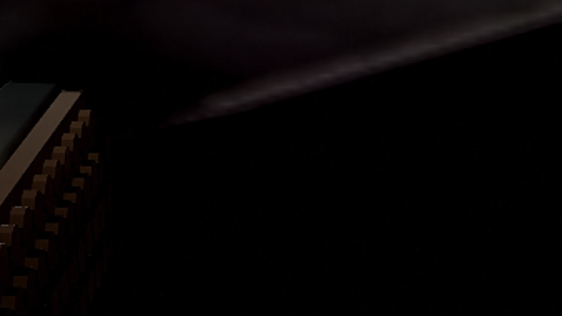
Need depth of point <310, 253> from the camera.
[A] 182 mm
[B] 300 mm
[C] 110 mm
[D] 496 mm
[A] 182 mm
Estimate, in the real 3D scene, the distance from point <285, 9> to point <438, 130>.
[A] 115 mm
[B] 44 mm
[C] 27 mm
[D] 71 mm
[C] 27 mm
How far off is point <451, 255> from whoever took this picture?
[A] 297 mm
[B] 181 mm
[B] 181 mm
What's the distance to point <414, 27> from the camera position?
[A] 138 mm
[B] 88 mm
[A] 138 mm
